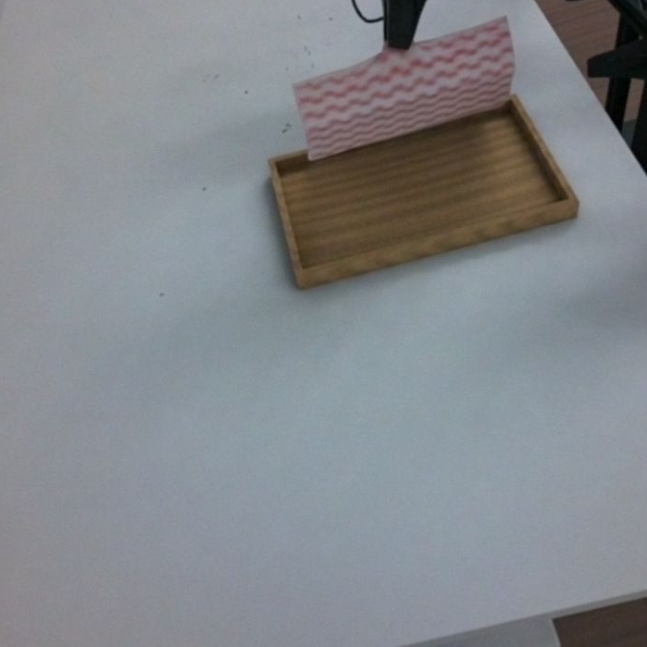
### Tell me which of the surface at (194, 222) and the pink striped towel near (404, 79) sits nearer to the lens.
The nearer one is the pink striped towel near (404, 79).

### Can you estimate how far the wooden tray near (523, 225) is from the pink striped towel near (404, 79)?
Approximately 206 mm.

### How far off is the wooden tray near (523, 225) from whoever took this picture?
849 mm.

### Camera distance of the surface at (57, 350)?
I'd estimate 865 mm.

